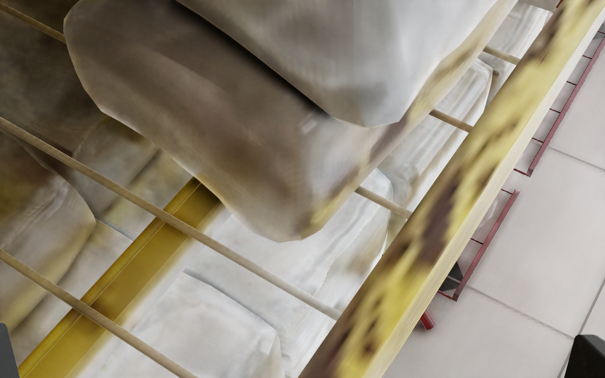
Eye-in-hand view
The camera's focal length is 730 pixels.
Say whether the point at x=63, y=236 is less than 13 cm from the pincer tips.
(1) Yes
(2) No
(2) No
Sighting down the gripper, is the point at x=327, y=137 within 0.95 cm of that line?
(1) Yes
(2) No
(2) No
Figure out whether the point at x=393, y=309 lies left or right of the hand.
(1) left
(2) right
(2) right
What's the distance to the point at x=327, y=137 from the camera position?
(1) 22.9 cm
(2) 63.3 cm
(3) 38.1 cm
(1) 22.9 cm
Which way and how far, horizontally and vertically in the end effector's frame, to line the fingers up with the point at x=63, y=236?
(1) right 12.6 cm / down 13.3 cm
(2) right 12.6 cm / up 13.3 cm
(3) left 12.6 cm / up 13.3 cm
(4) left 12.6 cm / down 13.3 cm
(4) left 12.6 cm / down 13.3 cm
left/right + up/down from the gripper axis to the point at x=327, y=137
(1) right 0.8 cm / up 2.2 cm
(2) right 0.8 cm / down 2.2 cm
(2) right 0.8 cm / down 2.2 cm
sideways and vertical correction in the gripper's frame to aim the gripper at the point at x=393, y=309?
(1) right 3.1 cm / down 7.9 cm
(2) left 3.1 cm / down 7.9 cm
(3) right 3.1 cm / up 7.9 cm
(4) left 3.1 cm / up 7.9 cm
(1) right 3.1 cm / down 7.9 cm
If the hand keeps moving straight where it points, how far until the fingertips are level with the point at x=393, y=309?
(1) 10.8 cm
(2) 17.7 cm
(1) 10.8 cm
